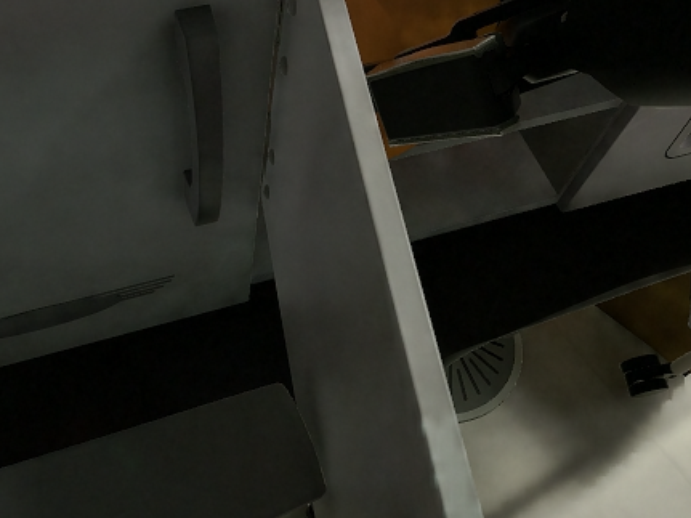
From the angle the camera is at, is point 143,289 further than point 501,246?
No

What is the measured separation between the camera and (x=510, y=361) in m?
1.085

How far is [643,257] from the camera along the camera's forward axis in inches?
25.04

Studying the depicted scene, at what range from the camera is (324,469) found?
1.009 feet

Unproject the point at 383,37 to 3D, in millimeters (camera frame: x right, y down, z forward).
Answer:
(17, -102, 351)

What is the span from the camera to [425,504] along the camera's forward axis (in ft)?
0.602

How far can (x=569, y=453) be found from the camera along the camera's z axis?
1.034 metres

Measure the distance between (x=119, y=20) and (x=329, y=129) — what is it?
0.293ft

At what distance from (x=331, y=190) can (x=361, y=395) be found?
0.067m

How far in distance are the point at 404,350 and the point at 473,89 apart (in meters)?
0.110

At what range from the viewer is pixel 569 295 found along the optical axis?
60.5 cm

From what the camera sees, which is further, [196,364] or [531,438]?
[531,438]

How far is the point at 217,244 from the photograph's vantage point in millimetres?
426

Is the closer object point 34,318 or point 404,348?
point 404,348

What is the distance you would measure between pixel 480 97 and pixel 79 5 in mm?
140

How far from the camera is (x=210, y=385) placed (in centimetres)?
51.7

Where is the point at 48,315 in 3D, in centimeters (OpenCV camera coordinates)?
(-16.9, 3.2, 42.2)
